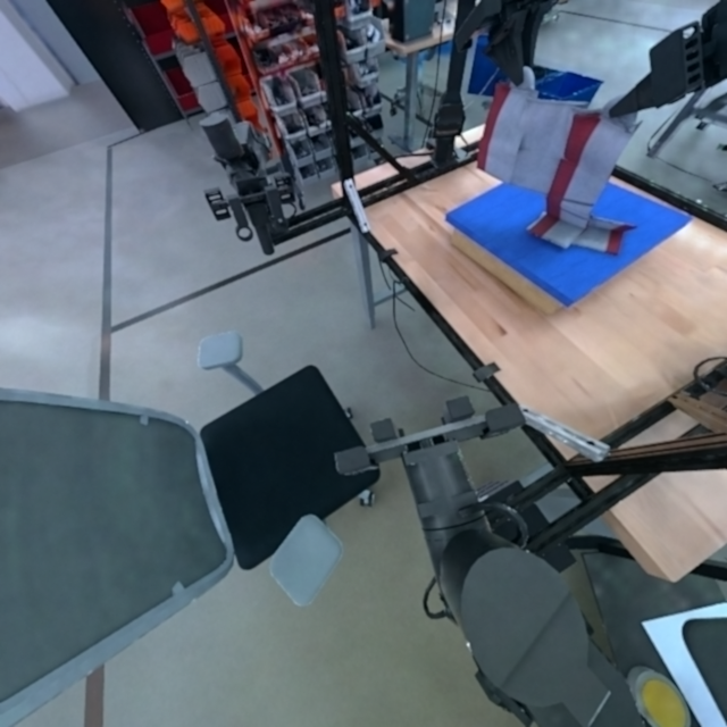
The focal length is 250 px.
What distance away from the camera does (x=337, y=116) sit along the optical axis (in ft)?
1.926

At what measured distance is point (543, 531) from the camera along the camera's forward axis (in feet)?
1.262

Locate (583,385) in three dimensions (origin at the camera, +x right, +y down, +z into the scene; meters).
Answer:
(0.427, 0.043, 0.481)

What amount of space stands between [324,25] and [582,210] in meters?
0.605

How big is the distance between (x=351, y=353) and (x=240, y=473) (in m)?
0.903

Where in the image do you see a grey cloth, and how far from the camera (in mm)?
[549,156], 443 mm

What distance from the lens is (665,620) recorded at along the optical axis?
2.694 ft

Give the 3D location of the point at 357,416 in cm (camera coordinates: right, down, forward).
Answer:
(-3.4, 28.9, 135.3)

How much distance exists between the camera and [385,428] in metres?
0.249

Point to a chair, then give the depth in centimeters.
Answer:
(125, 502), 52.9 centimeters

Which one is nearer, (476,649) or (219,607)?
(476,649)

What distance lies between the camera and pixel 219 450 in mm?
835

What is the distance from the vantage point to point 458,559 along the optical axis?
146mm

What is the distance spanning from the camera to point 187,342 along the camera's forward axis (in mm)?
1705

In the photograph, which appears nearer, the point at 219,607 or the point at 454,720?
the point at 454,720

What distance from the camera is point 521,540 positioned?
0.169 m

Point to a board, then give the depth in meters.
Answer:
[517,249], 0.546 meters

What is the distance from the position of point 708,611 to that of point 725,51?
1.493 m

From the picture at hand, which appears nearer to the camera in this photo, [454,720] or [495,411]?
[495,411]

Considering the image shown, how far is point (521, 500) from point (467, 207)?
0.657 m
